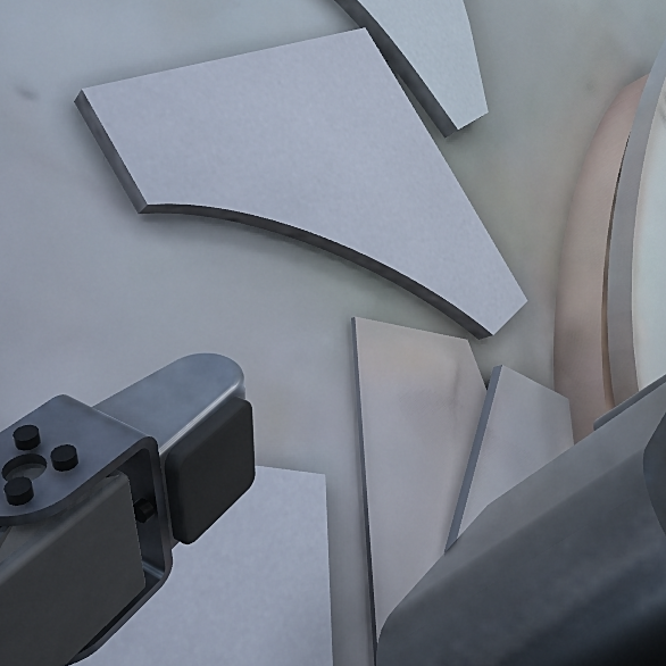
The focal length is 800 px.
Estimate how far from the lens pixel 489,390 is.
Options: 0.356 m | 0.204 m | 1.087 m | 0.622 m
0.356 m
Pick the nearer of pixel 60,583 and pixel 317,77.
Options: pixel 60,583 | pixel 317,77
pixel 60,583
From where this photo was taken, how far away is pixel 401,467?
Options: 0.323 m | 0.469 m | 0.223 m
0.323 m
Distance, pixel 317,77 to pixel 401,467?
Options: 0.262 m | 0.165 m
0.165 m
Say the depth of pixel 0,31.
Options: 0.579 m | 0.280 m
0.280 m
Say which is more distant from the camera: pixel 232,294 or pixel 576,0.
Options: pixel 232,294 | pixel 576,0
pixel 576,0
